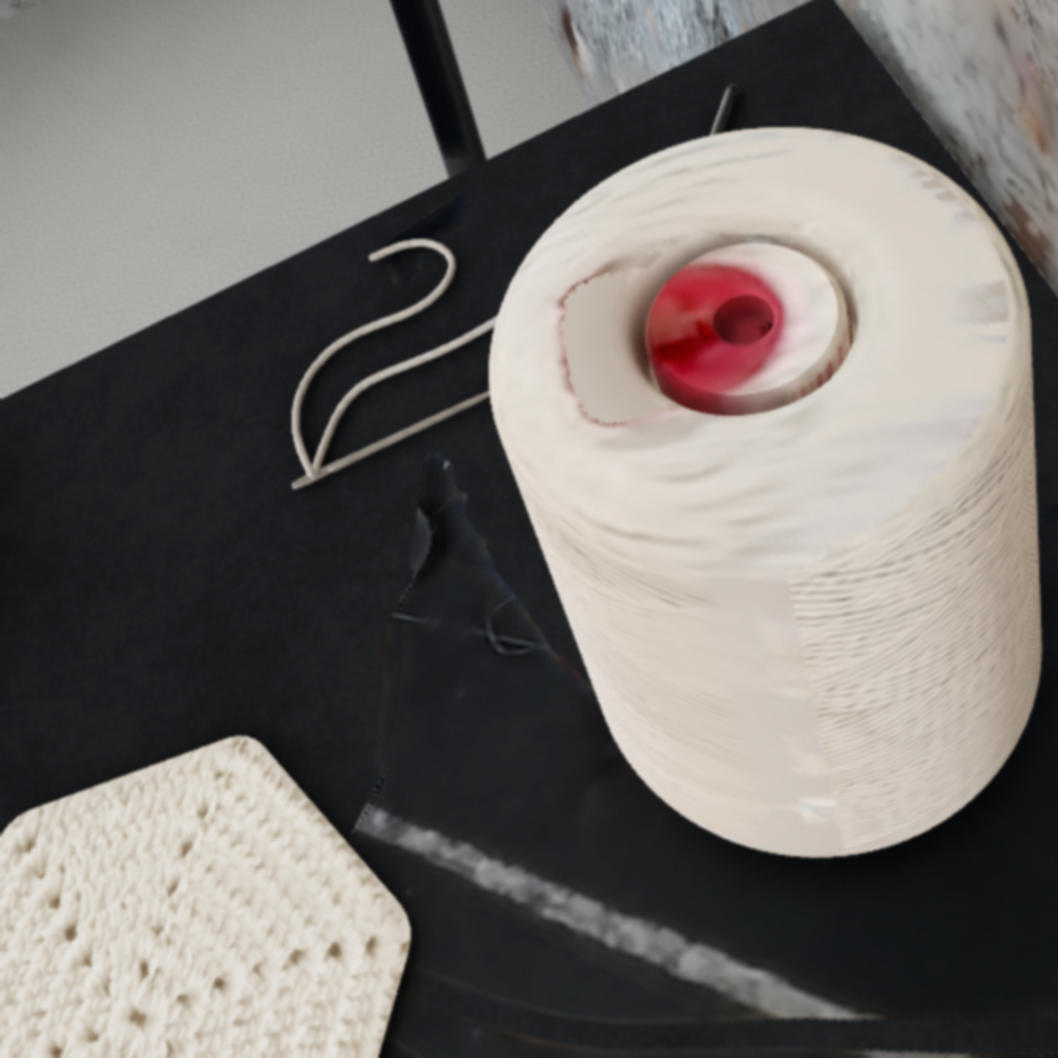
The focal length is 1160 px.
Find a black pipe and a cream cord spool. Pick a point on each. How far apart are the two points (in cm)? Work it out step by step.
Black pipe: at (441, 82), depth ≈ 64.3 cm
Cream cord spool: at (824, 531), depth ≈ 18.4 cm
Gap in the image plane ≈ 25.2 cm
Depth gap = 64.3 - 18.4 = 45.9 cm
Distance = √(gap in the image plane² + depth gap²) = √(25.2² + 45.9²) = 52.4 cm
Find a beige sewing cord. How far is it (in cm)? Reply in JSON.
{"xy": [307, 467], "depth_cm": 42.3}
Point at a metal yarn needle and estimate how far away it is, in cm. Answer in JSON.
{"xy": [357, 455], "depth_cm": 42.3}
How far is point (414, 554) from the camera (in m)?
0.401
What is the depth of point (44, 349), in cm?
155.6
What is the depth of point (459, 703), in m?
0.371
